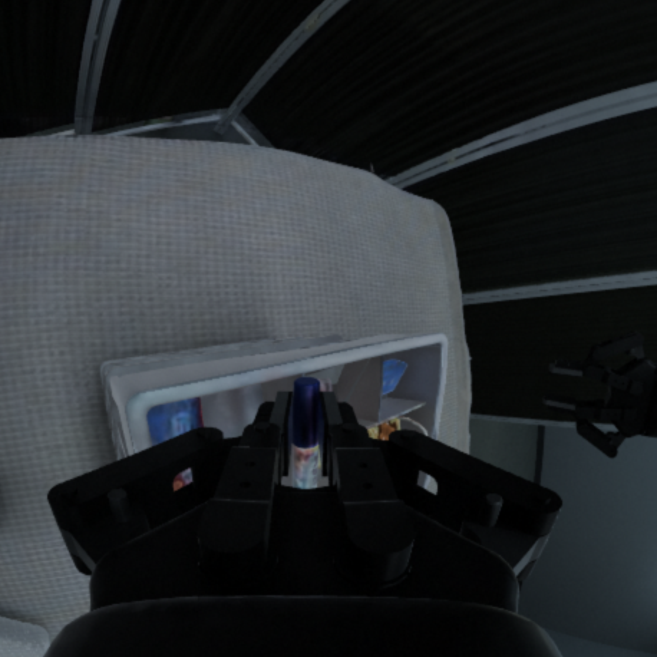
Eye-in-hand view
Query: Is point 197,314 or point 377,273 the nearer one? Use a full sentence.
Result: Of point 197,314 and point 377,273, the lower depth value goes to point 197,314.
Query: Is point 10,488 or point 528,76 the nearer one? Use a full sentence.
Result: Of point 10,488 and point 528,76, the lower depth value goes to point 10,488.
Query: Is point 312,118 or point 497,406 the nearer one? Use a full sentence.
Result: Of point 312,118 and point 497,406, the lower depth value goes to point 312,118.
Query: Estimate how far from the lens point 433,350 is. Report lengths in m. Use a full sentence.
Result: The depth of point 433,350 is 0.250 m.
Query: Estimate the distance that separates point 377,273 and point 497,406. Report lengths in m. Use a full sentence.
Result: The 3D distance between point 377,273 and point 497,406 comes to 1.167 m.
